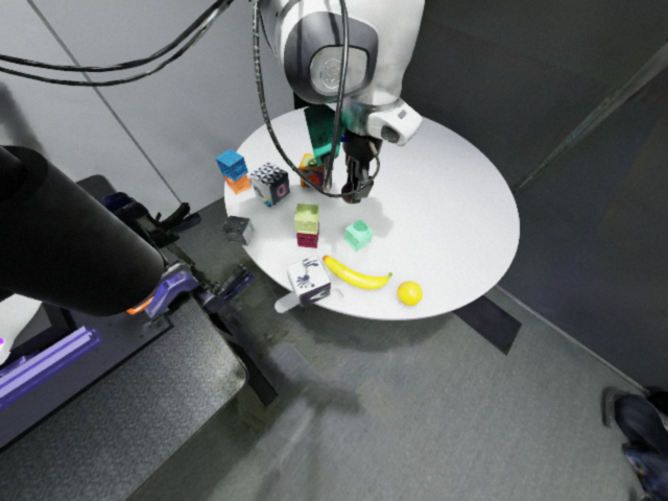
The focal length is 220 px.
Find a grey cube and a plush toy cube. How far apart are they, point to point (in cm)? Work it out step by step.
Grey cube: pixel (238, 231), depth ~ 56.2 cm
Plush toy cube: pixel (309, 275), depth ~ 48.6 cm
Gap in the image plane ~ 21.5 cm
Depth gap = 56.2 - 48.6 = 7.6 cm
Straight-line distance = sqrt(gap in the image plane**2 + depth gap**2) = sqrt(21.5**2 + 7.6**2) = 22.8 cm
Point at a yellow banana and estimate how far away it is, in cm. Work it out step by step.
Location: (350, 276)
Opposite edges: (326, 267), (386, 283)
Span in the image = sqrt((386 - 326)**2 + (283 - 267)**2) = 62 px
Real span ~ 15.3 cm
Depth = focal length * real span / span in the image = 220 * 15.3 / 62 = 54.3 cm
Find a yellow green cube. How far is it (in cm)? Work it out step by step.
Location: (306, 219)
Opposite edges: (305, 233), (307, 204)
Span in the image = sqrt((307 - 305)**2 + (233 - 204)**2) = 29 px
Real span ~ 7.3 cm
Depth = focal length * real span / span in the image = 220 * 7.3 / 29 = 55.4 cm
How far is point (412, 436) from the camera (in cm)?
100.6
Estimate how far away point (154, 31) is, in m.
0.89
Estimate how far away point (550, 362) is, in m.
1.22
